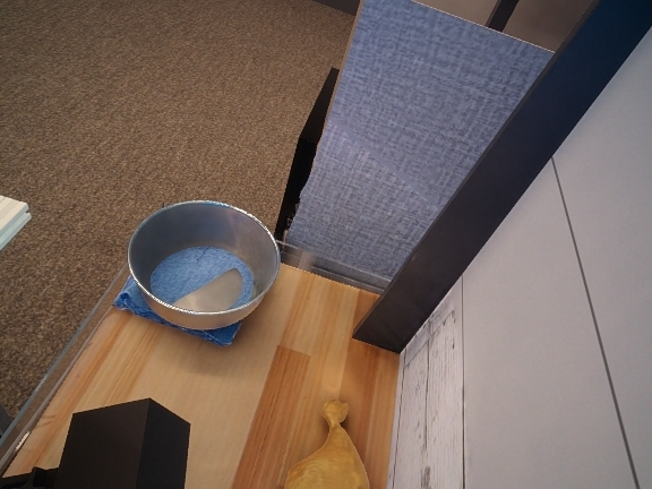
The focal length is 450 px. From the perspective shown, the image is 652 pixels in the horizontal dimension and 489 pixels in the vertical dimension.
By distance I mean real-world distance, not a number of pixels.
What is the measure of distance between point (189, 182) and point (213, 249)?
86.8 centimetres

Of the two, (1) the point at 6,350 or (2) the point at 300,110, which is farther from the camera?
(2) the point at 300,110

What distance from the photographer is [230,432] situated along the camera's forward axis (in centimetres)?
32.7

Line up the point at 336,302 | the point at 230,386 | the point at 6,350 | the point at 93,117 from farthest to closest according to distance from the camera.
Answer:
the point at 93,117 → the point at 6,350 → the point at 336,302 → the point at 230,386

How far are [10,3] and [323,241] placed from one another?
175.2 centimetres

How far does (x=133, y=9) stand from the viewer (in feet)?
5.792

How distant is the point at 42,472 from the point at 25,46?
1674 mm

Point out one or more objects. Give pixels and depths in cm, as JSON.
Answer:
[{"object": "cloth", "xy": [208, 265], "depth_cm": 40.5}, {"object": "silver metal pot", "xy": [264, 257], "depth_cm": 40.2}]

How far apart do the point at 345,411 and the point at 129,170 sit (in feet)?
3.467

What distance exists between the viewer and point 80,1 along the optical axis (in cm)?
170.3

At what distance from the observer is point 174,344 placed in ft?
1.181

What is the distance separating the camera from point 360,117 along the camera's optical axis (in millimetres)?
367

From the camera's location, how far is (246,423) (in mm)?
334

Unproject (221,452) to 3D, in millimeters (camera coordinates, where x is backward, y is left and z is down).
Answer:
(-317, 73, 144)

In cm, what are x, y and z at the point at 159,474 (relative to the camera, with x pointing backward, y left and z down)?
(-12.8, 4.7, 6.5)

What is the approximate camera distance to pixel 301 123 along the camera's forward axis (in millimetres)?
1548

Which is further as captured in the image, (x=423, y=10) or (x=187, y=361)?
(x=187, y=361)

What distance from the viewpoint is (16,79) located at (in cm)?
132.1
